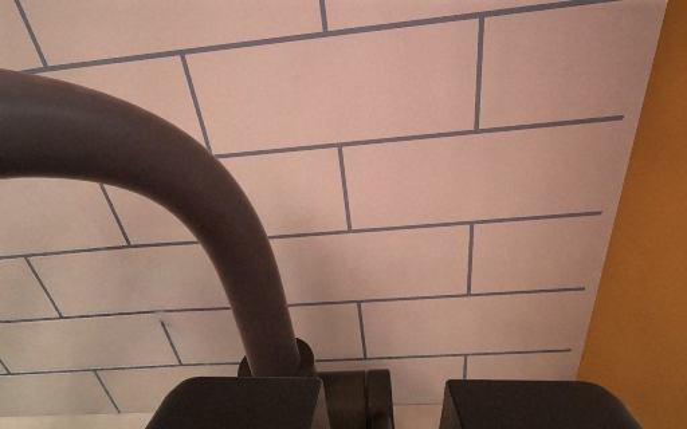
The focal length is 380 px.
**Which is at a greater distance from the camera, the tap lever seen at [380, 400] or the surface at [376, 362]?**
surface at [376, 362]

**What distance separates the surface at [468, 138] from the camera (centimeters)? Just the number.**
13.7

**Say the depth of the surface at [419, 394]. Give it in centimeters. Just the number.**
20.2

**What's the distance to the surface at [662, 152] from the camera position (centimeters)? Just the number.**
12.1

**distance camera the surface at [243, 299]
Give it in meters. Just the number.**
0.129

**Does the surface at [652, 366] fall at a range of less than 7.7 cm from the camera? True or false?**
False

